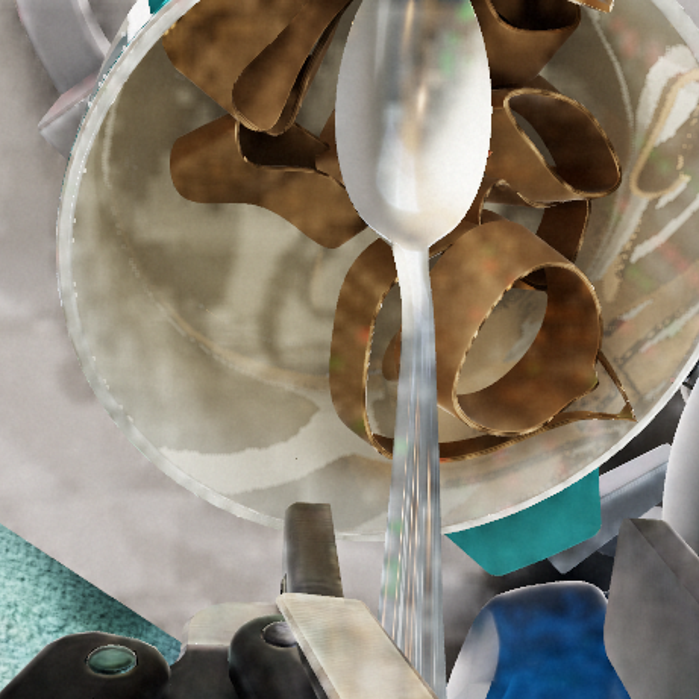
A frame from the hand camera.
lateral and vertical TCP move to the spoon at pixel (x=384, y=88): left: 7 mm; up: 66 mm
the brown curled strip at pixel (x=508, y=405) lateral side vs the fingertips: right
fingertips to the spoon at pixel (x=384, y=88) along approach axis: 69 mm
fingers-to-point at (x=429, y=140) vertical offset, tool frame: up: 57 mm
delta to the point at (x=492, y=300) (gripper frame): right: 15 mm; up: 25 mm; forward: 67 mm
